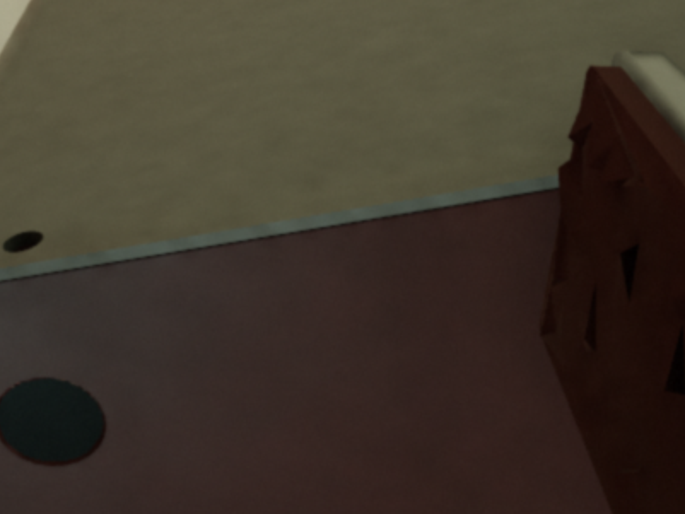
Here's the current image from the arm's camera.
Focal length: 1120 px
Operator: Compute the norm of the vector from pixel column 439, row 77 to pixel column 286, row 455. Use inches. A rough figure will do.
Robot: Roughly 2 in.
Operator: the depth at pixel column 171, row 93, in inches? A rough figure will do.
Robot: Depth: 6 in.
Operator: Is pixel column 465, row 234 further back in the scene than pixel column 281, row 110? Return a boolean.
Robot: False
